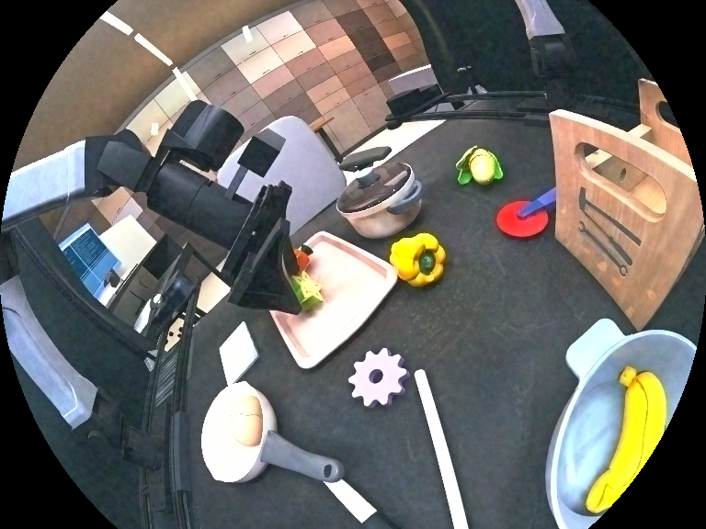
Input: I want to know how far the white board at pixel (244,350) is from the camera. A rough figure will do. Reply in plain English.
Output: Close to 12 inches.
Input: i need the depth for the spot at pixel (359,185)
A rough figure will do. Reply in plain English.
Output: The camera is 12 inches from the spot at pixel (359,185).
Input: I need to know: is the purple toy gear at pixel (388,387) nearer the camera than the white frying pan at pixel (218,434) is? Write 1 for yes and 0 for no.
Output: 1
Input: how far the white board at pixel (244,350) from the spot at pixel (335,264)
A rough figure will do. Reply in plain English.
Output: Roughly 7 inches.
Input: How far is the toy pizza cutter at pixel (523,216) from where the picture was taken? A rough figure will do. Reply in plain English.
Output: 8 inches or so.
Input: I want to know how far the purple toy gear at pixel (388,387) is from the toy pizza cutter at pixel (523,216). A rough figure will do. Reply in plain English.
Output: I get 8 inches.
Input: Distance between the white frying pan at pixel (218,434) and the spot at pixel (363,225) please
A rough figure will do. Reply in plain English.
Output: It comes to 13 inches.
